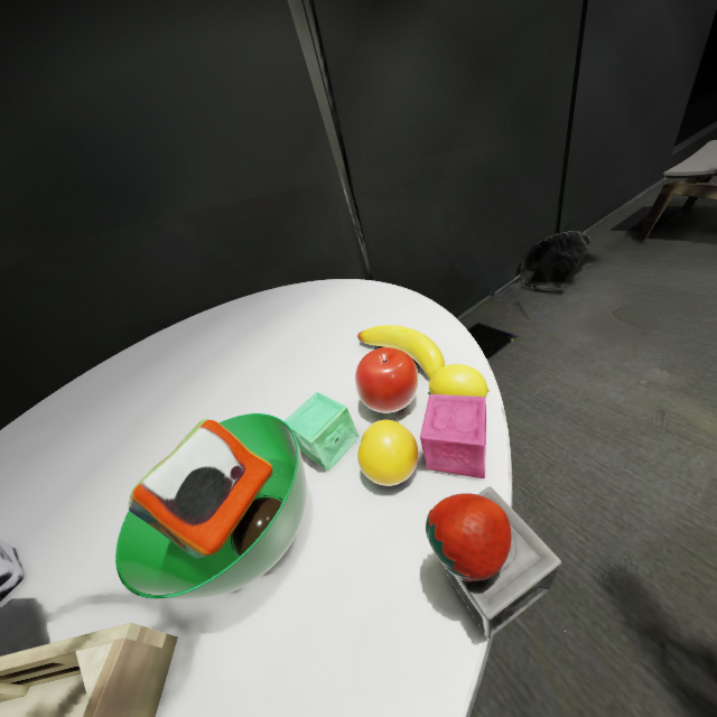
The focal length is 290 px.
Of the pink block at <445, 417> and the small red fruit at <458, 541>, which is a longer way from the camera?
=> the pink block
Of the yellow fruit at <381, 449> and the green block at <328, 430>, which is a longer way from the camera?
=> the green block
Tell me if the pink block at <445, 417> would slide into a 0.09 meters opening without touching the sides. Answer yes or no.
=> yes
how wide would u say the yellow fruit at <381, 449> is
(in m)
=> 0.054 meters
